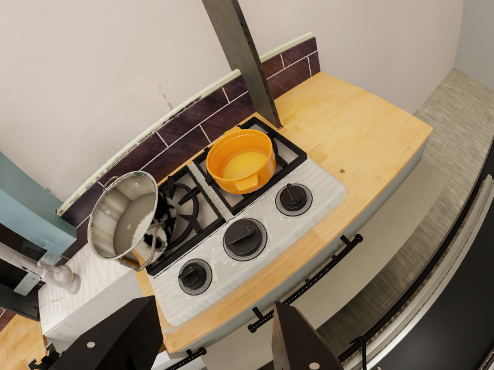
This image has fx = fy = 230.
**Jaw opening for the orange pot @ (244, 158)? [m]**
Around 0.092 m

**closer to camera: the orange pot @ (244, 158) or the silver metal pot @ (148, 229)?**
The silver metal pot

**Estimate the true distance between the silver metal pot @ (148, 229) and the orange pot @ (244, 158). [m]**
Around 0.169 m

